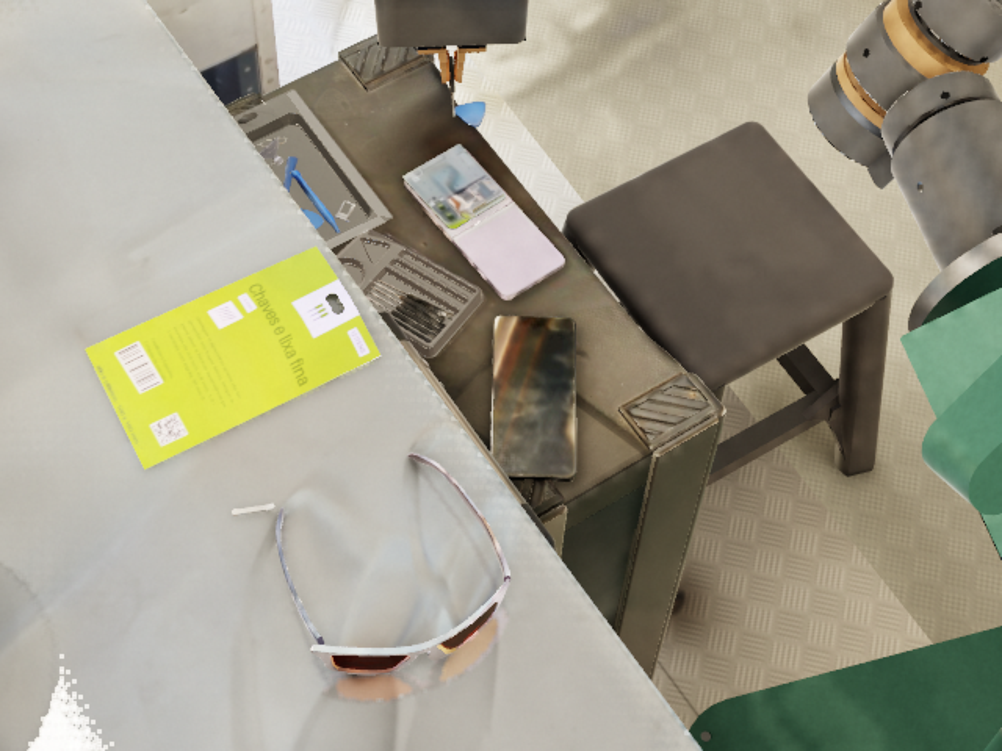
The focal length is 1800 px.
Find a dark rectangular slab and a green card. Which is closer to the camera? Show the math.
Dark rectangular slab: at (531, 434), depth ≈ 157.8 cm
Green card: at (180, 352), depth ≈ 134.4 cm
Comparison: 134.4 < 157.8
Closer: green card
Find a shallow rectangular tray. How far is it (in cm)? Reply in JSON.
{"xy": [327, 180], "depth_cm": 172.3}
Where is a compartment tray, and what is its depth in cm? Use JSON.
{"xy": [434, 282], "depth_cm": 165.7}
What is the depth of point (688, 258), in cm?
203.8
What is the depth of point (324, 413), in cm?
132.2
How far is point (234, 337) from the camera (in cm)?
135.0
